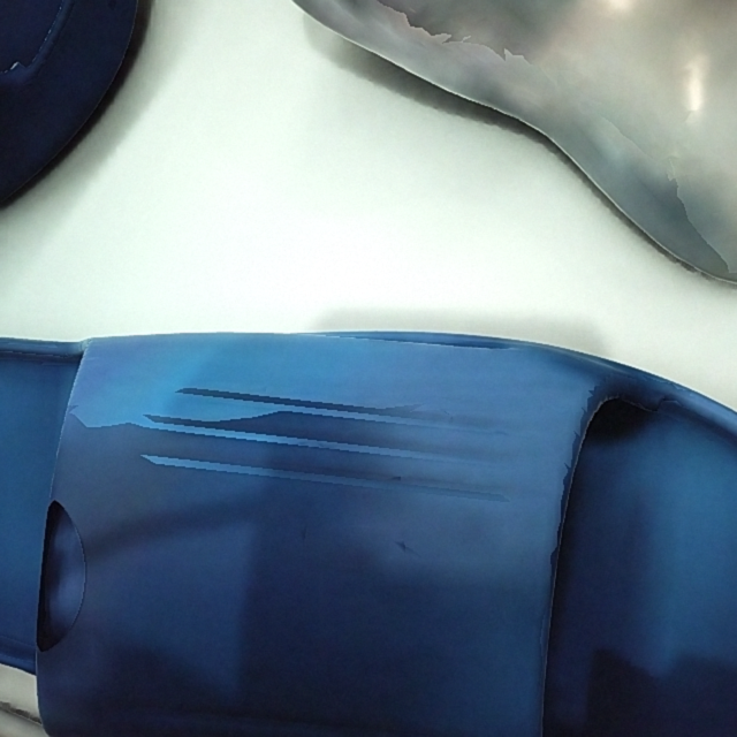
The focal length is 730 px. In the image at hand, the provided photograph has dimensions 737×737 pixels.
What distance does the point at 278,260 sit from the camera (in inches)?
8.03

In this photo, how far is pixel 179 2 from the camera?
221 millimetres

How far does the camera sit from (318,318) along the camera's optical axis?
7.83 inches

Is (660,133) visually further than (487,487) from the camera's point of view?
Yes

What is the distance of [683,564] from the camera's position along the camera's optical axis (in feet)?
0.482

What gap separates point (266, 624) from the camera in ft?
0.372

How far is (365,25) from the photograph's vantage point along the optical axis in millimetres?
165

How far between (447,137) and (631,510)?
0.348 ft

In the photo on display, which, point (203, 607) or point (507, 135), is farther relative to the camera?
point (507, 135)

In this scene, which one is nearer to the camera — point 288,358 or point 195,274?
point 288,358

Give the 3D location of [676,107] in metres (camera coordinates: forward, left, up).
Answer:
(0.149, -0.063, 0.053)

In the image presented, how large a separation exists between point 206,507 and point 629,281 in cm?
11.8

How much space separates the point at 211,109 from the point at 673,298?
5.47 inches

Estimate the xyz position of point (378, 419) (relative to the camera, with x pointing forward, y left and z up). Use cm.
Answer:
(12.2, -0.2, -0.9)

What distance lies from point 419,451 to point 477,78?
0.094 metres

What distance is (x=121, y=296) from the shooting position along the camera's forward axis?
8.54 inches

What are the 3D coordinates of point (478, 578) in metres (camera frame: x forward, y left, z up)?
(0.115, -0.017, -0.033)

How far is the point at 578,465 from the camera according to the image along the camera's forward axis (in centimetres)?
15.4

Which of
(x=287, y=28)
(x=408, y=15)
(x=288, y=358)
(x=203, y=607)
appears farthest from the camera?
(x=287, y=28)

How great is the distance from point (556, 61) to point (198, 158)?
0.351ft

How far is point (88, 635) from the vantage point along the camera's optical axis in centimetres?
11.2

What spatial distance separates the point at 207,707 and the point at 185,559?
0.083 ft

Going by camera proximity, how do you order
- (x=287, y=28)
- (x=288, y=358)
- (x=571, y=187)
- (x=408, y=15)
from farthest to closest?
(x=287, y=28) > (x=571, y=187) > (x=408, y=15) > (x=288, y=358)
